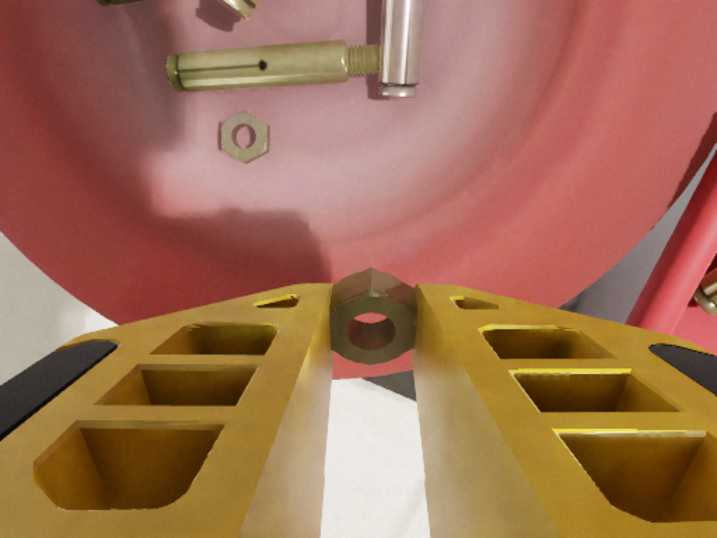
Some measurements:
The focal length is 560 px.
Relative to my fingers, the metal bolt at (x=408, y=30) is on my right.
Compared with the fingertips, the gold anchor bolt at (x=256, y=59) sits off to the side by 1 in left.
The gold anchor bolt at (x=256, y=59) lies at roughly 6 in from the camera.
